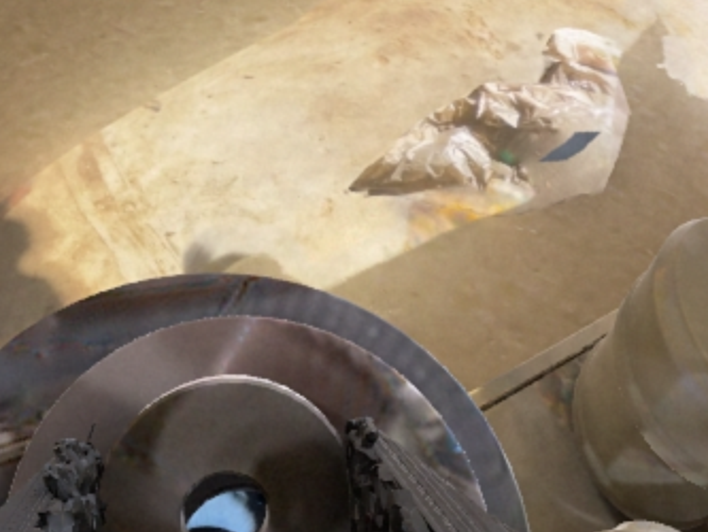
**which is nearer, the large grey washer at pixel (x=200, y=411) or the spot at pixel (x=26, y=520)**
The spot at pixel (x=26, y=520), it seems.

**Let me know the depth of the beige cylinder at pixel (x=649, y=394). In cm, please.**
Looks like 22.9 cm.

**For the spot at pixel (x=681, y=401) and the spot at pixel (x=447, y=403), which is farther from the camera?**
The spot at pixel (x=681, y=401) is further away.

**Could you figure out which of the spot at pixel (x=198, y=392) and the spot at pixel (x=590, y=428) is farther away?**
My answer is the spot at pixel (x=590, y=428).

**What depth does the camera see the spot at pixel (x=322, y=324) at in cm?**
I'd say 14.1 cm.

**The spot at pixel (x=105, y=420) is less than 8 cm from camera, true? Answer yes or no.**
no

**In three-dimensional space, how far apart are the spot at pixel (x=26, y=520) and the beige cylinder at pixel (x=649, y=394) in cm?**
They're about 20.9 cm apart.

